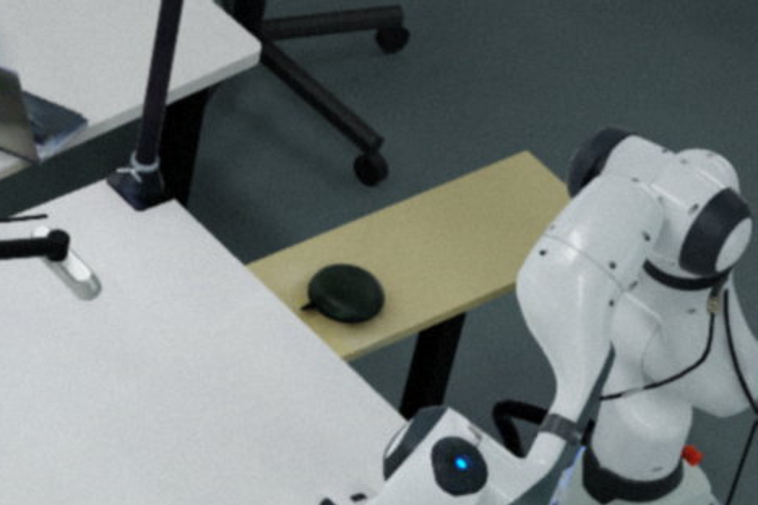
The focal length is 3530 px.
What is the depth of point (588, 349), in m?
3.818
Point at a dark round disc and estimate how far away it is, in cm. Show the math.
Position in the image: (336, 289)
Edges: (310, 281), (382, 305)
Apparent size = √((382 − 310)² + (305 − 281)²) = 76 px
True size ≈ 10.0 cm
Depth = focal length × true size ÷ apparent size = 3530 × 10.0 ÷ 76 = 464.5 cm
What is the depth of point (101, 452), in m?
4.278
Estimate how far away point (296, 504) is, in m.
4.258
